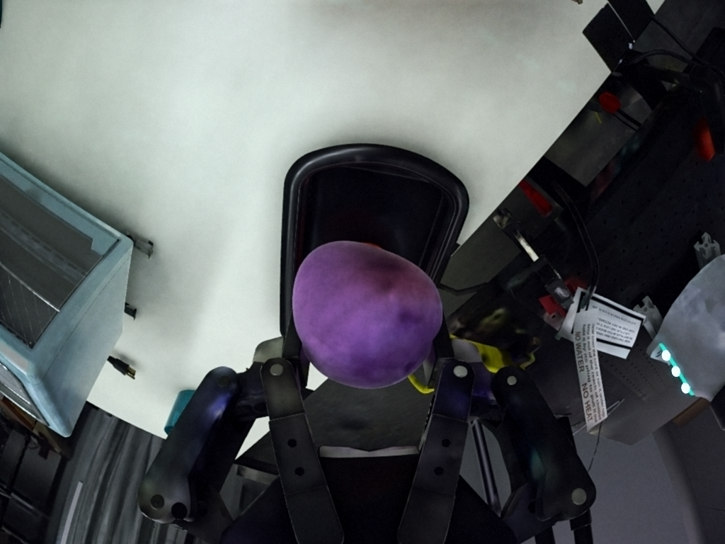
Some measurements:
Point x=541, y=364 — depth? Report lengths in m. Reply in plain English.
About 0.374 m from the camera.
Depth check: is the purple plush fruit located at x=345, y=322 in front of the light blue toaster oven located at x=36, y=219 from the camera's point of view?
yes
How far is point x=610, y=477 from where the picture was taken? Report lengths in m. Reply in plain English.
Estimated at 1.054 m.
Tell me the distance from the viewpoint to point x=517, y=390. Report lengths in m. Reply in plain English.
Roughly 0.095 m.
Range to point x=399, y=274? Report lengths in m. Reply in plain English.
0.112 m.
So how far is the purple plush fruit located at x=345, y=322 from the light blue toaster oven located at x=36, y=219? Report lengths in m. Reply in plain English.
Roughly 0.330 m in a straight line.
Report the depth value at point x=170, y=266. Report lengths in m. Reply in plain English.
I'd say 0.324 m.
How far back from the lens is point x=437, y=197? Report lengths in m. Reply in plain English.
Looks like 0.278 m.
